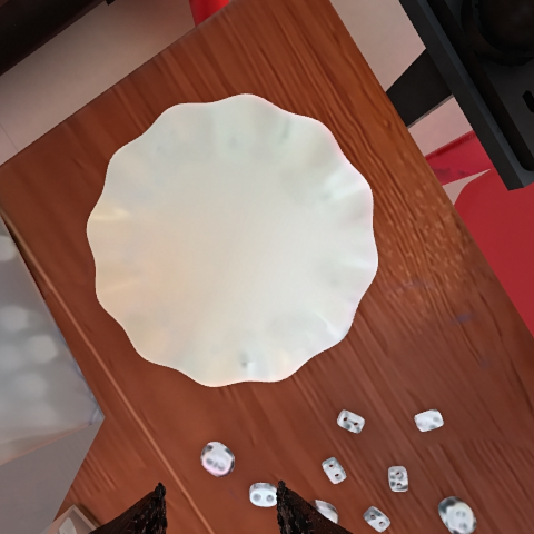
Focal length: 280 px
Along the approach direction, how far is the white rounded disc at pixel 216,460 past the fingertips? The approach depth from the fingertips to the white rounded disc at pixel 216,460 is about 108 millimeters.
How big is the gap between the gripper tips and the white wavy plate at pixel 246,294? The white wavy plate sits 123 millimeters from the gripper's fingertips.
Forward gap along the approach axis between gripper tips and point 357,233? Only counting the approach direction, point 357,233 is forward of the fingertip plane by 67 millimeters.
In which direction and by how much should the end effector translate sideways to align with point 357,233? The sideways correction needed to align the end effector with point 357,233 is 89 millimeters to the right.
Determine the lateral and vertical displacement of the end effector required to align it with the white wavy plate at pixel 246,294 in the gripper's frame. To line the gripper up with the white wavy plate at pixel 246,294 in its own frame, it should move 16 millimeters to the right and 80 millimeters up.
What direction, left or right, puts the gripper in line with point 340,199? In the photo, point 340,199 is found to the right of the gripper.
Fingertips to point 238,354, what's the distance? Measured at the fingertips, my distance to point 238,354 is 96 millimeters.
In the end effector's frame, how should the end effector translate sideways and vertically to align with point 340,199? The in-plane displacement from the gripper axis to point 340,199 amounts to 76 millimeters to the right and 143 millimeters up.
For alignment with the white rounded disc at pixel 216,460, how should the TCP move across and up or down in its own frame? To line the gripper up with the white rounded disc at pixel 216,460 in its own frame, it should move 7 millimeters to the left and 48 millimeters down.
